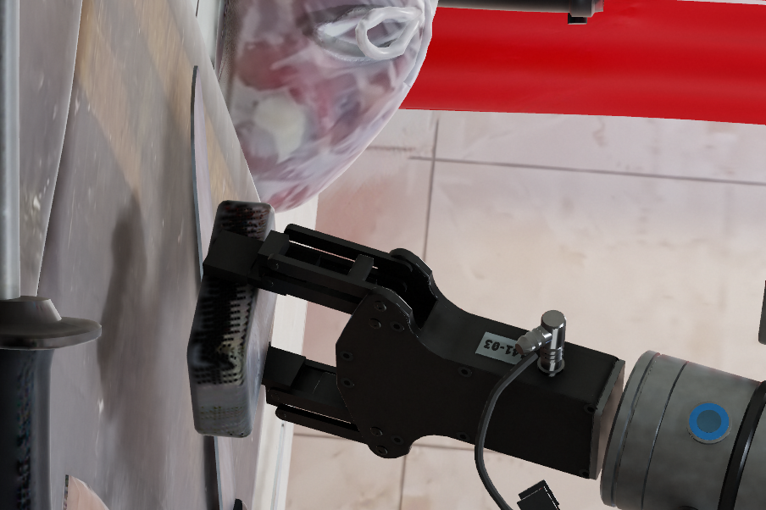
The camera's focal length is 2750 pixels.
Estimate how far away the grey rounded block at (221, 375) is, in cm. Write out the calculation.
Real span ≈ 5.7 cm
Endpoints: (211, 435), (239, 284)
Span in pixels = √((239 - 211)² + (435 - 284)²) = 154 px
Depth = focal length × real span / span in pixels = 2750 × 5.7 / 154 = 101.8 cm
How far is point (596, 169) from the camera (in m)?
2.940
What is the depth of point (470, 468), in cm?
285.7
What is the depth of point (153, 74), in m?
1.053
